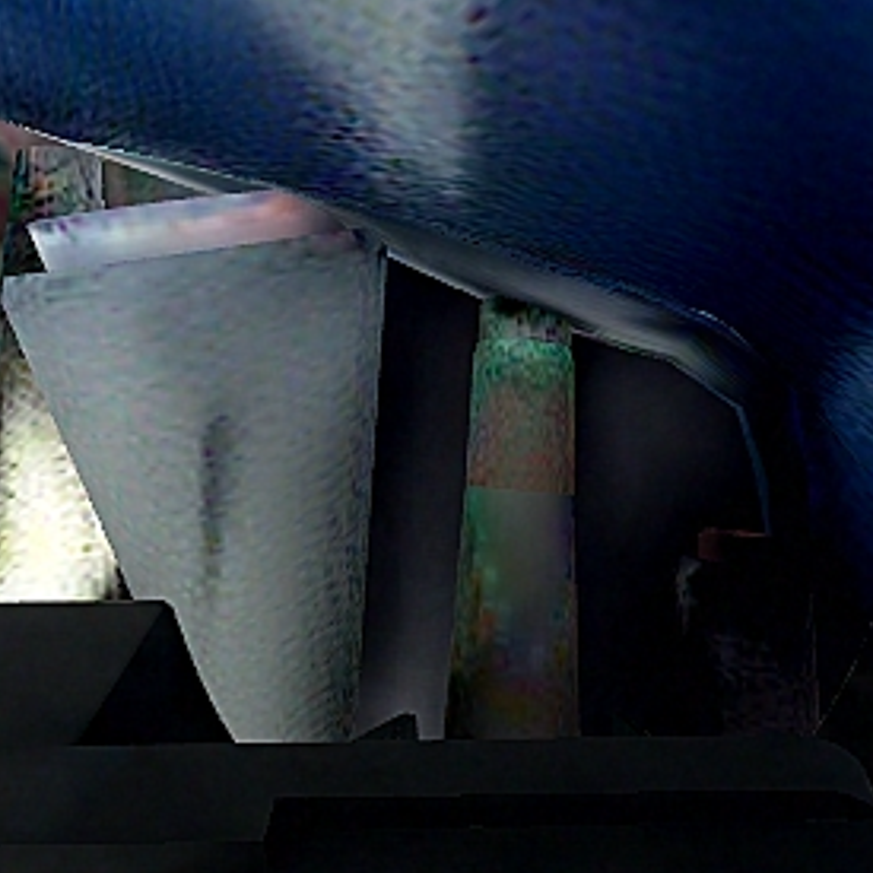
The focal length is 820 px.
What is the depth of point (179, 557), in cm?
12.9
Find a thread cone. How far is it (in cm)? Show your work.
Pixel: (538, 668)
Opposite edges: (464, 517), (573, 517)
Size in pixels = 573 - 464 = 109 px
Physical size ≈ 2.0 cm
Depth = focal length × physical size / size in pixels = 820 × 2.0 / 109 = 15.0 cm
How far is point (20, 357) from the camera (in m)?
0.159
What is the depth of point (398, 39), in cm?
9.1
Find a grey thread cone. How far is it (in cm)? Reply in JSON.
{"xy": [214, 499], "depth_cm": 12.7}
